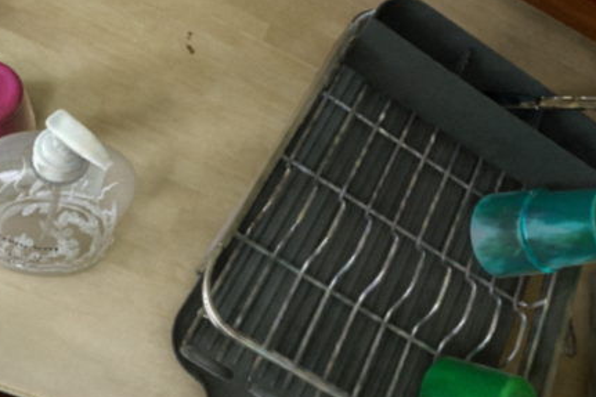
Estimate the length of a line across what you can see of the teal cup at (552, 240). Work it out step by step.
True size ≈ 8.1 cm
Opposite edges: (547, 189), (556, 271)
Size in the image = √((556 − 547)² + (271 − 189)²) = 82 px
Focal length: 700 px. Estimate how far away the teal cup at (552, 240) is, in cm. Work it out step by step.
Depth = focal length × true size ÷ size in the image = 700 × 8.1 ÷ 82 = 69.1 cm
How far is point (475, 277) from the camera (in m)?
0.718
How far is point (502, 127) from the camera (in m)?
0.709
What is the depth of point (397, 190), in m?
0.738
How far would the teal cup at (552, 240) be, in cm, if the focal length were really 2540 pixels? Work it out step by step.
Depth = focal length × true size ÷ size in the image = 2540 × 8.1 ÷ 82 = 250.9 cm
